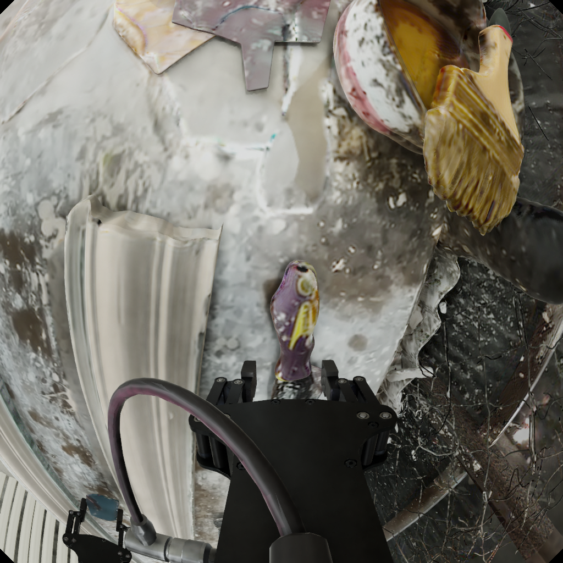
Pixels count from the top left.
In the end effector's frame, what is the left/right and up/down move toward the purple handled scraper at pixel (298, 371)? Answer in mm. 8 millimeters right, 13 millimeters down
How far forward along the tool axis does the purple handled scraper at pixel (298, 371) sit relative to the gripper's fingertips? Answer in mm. 30 millimeters
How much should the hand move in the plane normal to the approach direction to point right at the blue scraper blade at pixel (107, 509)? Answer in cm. 23.7 centimeters left, 24.6 centimeters down
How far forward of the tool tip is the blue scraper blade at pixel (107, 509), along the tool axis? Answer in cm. 0.7 centimeters
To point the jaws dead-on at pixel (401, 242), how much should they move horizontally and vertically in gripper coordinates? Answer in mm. 96 millimeters right, 89 millimeters up
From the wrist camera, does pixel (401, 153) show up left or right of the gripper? right
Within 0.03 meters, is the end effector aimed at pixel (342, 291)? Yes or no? no
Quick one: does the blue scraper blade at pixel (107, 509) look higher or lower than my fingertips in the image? lower
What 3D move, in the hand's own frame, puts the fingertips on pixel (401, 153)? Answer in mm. 91 millimeters right, 161 millimeters up, 34 millimeters forward
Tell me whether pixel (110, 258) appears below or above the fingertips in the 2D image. above
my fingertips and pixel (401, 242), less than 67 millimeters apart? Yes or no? no
